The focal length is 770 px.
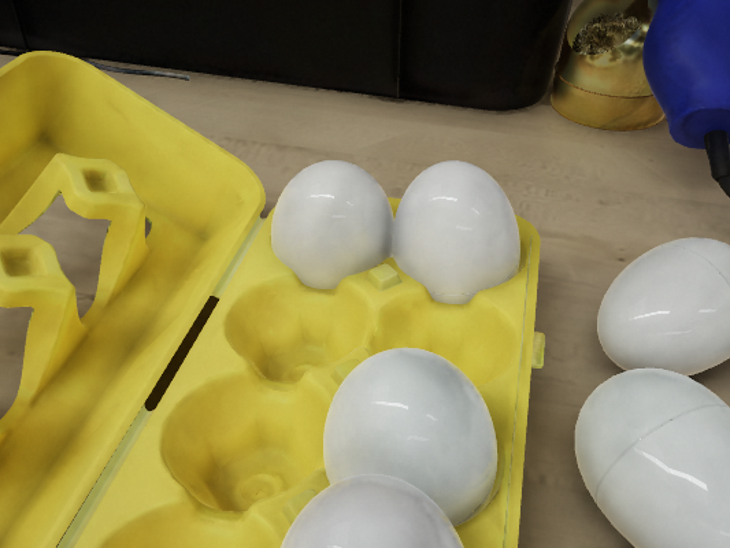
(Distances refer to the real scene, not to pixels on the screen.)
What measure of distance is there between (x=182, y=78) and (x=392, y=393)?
0.353 metres

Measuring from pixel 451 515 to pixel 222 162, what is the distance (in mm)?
177

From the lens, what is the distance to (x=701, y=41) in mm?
319

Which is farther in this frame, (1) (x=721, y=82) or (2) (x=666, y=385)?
(1) (x=721, y=82)

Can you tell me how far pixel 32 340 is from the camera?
232 mm

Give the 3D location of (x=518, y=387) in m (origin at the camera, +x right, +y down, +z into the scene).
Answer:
(0.043, 0.032, 0.216)

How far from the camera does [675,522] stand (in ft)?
0.614

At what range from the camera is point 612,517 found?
20.3 centimetres

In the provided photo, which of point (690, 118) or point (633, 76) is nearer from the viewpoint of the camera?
point (690, 118)

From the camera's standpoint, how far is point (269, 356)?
0.266 meters

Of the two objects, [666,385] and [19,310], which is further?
[19,310]

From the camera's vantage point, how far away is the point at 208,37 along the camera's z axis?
46.0 centimetres

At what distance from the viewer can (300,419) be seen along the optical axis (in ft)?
0.750

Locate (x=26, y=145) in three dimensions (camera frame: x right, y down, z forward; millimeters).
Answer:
(-132, -50, 300)

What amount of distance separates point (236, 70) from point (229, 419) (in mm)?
293

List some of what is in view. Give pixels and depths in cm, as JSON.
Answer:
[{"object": "blue hot air gun", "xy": [686, 71], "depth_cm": 31.9}, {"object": "white egg", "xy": [696, 317], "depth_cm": 24.1}]

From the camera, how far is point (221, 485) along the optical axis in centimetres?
22.7

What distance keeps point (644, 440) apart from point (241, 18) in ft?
1.136
